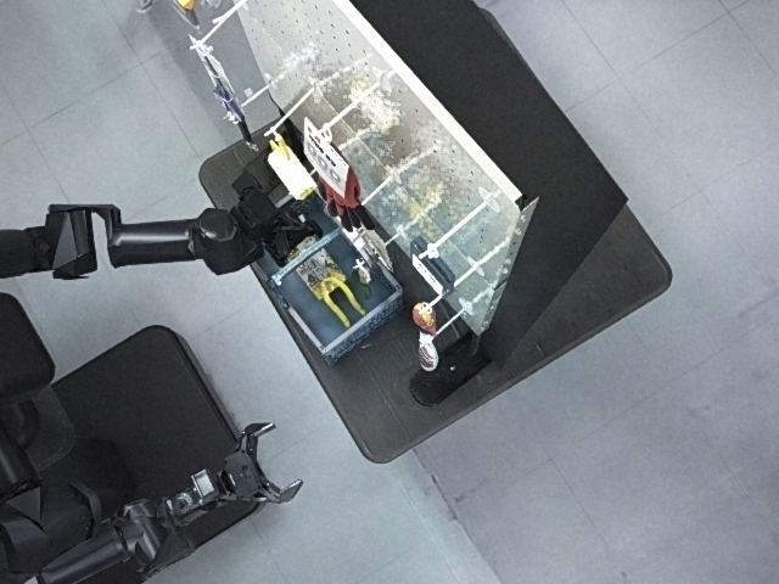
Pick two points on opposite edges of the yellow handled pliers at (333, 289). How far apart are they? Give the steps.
Physical size ≈ 7.0 cm
Edges: (319, 300), (346, 279)
Size in pixels = √((346 - 319)² + (300 - 279)²) = 34 px
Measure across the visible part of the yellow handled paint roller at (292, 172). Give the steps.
Physical size ≈ 10.3 cm
Edges: (270, 142), (308, 194)
Size in pixels = √((308 - 270)² + (194 - 142)²) = 64 px
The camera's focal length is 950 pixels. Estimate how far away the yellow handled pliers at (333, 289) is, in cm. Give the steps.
Distance from the camera = focal length × physical size / size in pixels = 950 × 7.0 / 34 = 195.6 cm
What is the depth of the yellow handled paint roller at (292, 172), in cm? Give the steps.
Distance from the camera = focal length × physical size / size in pixels = 950 × 10.3 / 64 = 152.9 cm
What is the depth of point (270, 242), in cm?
182.0
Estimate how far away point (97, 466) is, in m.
2.258
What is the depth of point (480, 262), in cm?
125.1
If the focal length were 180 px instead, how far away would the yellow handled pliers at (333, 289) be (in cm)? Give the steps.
Distance from the camera = focal length × physical size / size in pixels = 180 × 7.0 / 34 = 37.1 cm
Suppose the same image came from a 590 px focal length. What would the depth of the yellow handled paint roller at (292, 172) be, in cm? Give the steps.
Distance from the camera = focal length × physical size / size in pixels = 590 × 10.3 / 64 = 95.0 cm
